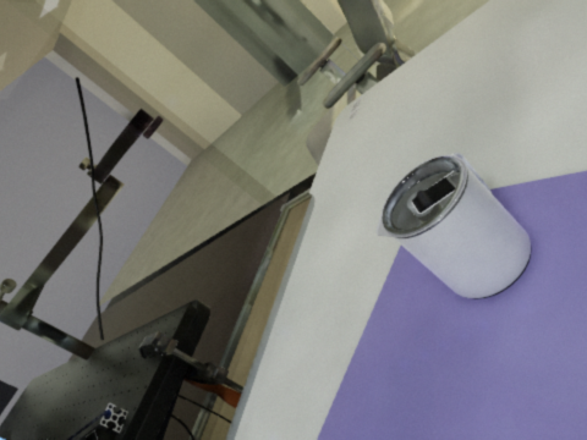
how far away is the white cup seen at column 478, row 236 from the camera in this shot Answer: roughly 340 mm
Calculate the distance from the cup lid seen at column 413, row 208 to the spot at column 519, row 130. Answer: roughly 209 mm
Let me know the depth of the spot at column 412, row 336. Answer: roughly 416 mm
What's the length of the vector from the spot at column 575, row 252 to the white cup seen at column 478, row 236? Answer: roughly 78 mm
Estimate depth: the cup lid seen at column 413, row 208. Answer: roughly 372 mm
